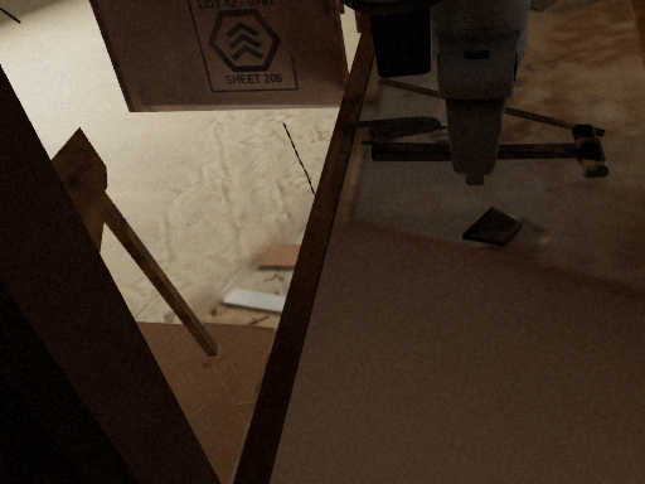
Question: Work out whether the surface at [334, 0] or the long brown wooden stick at pixel [552, 121] is the more distant one.
Answer: the surface at [334, 0]

Question: What's the front-to-back distance from the surface at [464, 54] to the hammer at pixel [586, 158], relative to the camera?
Answer: 0.096 m

Question: I want to know how far the small dark brown block at pixel [488, 228] is from the camera.
Answer: 0.683 m

Question: Say the depth of the surface at [484, 30].
Answer: 0.624 m

Question: the surface at [166, 43] or the surface at [460, 125] nearer to camera
Answer: the surface at [460, 125]

Question: In this picture, how far from the camera is the surface at [188, 43]?
Answer: 1.049 m

Question: how far is the hammer at pixel [586, 158] from the surface at [460, 125] in real life
Answer: 0.169 m

Question: Distance between the long brown wooden stick at pixel [552, 121] and the small dark brown block at pixel [488, 228] please
Answer: 0.184 m

